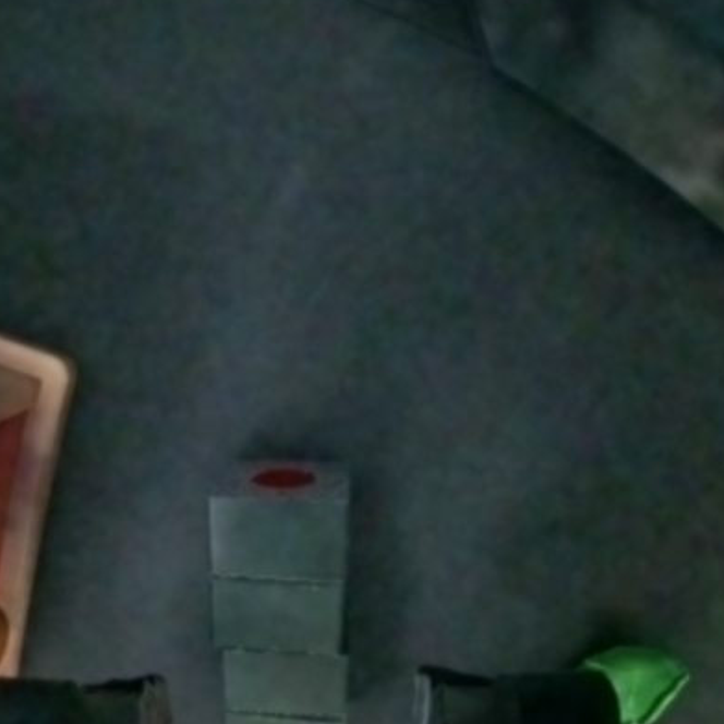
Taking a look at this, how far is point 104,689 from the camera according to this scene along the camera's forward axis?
0.144m

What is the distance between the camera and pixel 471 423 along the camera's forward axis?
0.213 metres

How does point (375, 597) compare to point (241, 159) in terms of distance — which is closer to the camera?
point (241, 159)

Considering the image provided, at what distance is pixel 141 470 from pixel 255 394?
4.6 cm

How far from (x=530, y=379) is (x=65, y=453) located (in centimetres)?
15.0

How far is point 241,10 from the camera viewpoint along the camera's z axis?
195mm

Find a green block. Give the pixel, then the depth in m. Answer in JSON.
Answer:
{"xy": [316, 684], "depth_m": 0.186}

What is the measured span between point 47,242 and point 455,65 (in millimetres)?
135

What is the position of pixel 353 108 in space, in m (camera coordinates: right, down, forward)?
(-0.001, -0.075, 0.200)

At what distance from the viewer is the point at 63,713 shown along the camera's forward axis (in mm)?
105

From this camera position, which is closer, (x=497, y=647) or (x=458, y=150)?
(x=458, y=150)

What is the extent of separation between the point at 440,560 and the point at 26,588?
143 mm

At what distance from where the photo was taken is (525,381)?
0.211 meters

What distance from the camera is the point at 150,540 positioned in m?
0.220

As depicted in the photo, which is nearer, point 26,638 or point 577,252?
point 577,252

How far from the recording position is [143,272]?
0.679 feet

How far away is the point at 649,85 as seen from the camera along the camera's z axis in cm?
16.0

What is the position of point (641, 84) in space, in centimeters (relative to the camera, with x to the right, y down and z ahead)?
(7.0, -7.2, 16.0)
